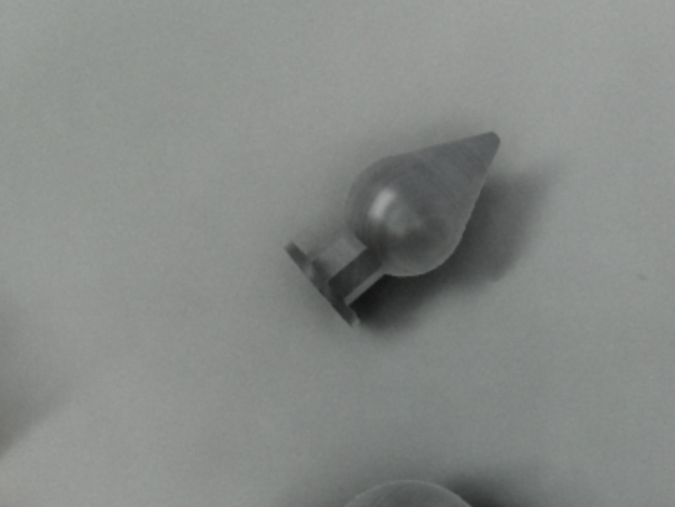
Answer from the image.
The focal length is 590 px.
Out of the spot at pixel (55, 304) and the spot at pixel (515, 488), closest to the camera is the spot at pixel (515, 488).
Comparing the grey teardrop ornament near (396, 230) and the spot at pixel (511, 4), the smaller distance from the camera belongs to the grey teardrop ornament near (396, 230).
The z-distance from the camera to the spot at pixel (585, 246) is 166 mm.
Of the two, the spot at pixel (428, 110) and the spot at pixel (20, 504), the farther is the spot at pixel (428, 110).
The spot at pixel (67, 403) lies at roughly 166 mm from the camera.
